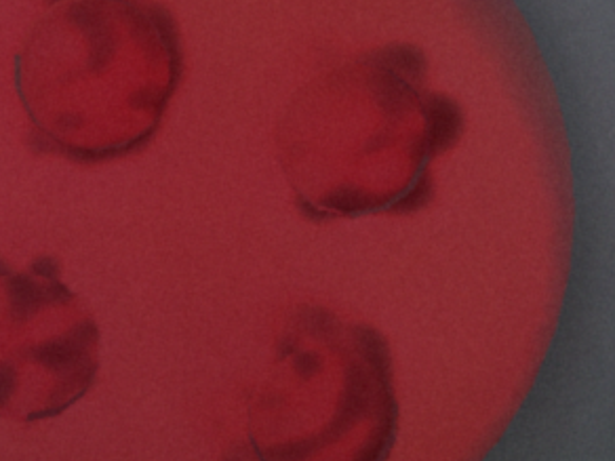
The camera's distance to point (215, 291) comes out to 121 mm.
The estimated depth of the coral round mold near (100, 238) from the camera is 119 mm.
Measured in 3D, the distance from the coral round mold near (100, 238) to point (215, 291) is 12 mm.
The depth of point (365, 441) is 127 mm.
The camera's distance to point (443, 161) comes out to 120 mm.
The scene depth at point (30, 371) is 124 mm.
Point (91, 302) lies at roughly 120 mm from the camera.
The scene depth at point (45, 26) is 119 mm.
